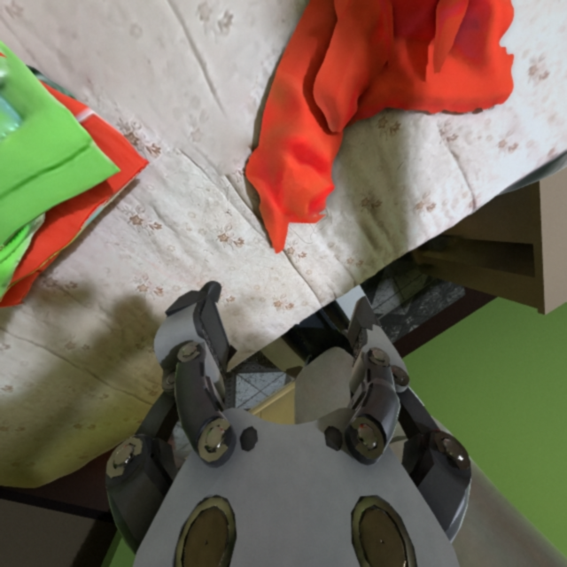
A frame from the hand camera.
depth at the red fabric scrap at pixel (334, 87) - 19.4 cm
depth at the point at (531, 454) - 88.3 cm
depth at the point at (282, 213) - 26.7 cm
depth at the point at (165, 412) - 6.7 cm
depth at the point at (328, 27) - 19.1 cm
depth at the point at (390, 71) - 22.5 cm
